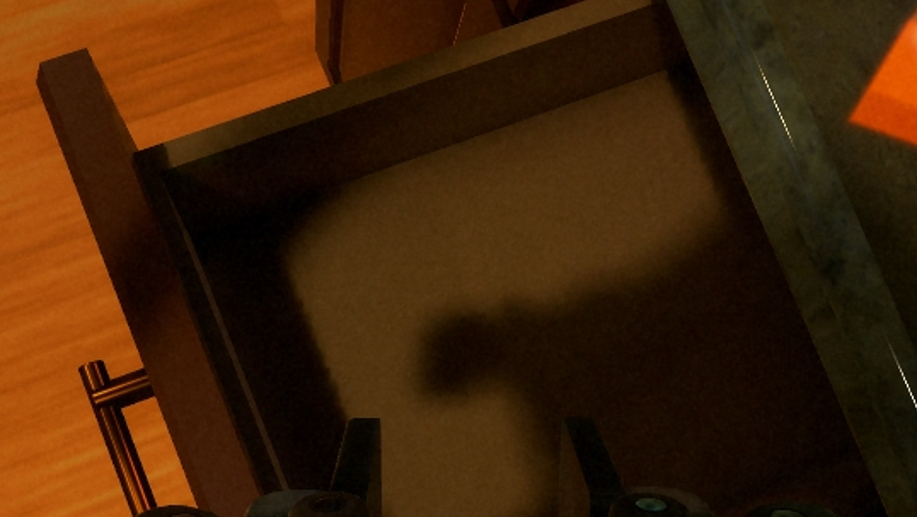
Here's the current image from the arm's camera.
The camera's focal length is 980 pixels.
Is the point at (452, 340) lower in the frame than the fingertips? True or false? False.
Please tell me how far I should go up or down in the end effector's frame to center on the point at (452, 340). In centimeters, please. Down by 5.1 centimeters.
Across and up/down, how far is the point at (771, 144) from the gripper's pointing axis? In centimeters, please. Right by 9.3 centimeters and up by 5.0 centimeters.
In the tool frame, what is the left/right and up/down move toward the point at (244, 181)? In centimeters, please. Left by 8.7 centimeters and up by 2.6 centimeters.
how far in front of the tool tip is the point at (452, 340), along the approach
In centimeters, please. 26.7 centimeters.
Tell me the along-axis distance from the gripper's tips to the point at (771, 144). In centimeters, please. 12.9 centimeters.
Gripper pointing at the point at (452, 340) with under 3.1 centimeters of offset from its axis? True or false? False.
